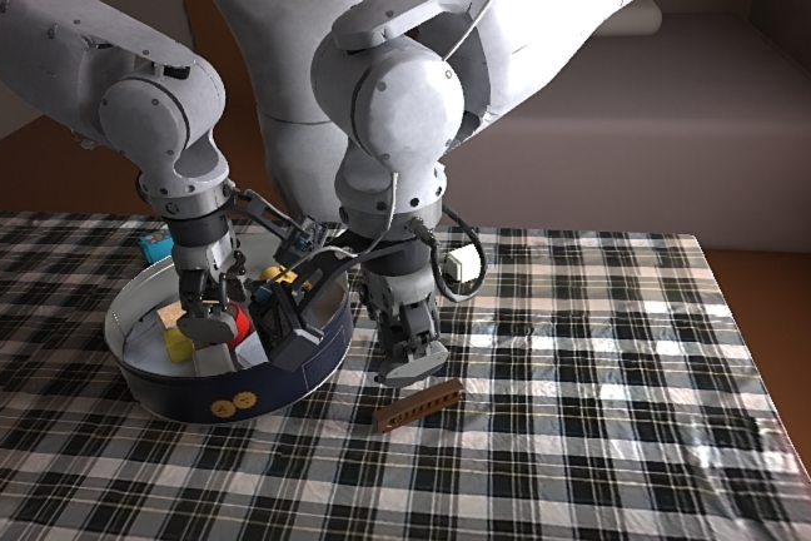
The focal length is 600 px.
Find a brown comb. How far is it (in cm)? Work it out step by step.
Location: (411, 407)
Opposite edges: (373, 424), (463, 385)
Apparent size = √((463 - 373)² + (424 - 385)²) = 98 px
Actual size ≈ 9.7 cm
Depth = focal length · actual size / apparent size = 600 · 9.7 / 98 = 59.4 cm
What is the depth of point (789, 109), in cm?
186.8
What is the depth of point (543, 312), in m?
0.709
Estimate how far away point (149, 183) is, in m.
0.537
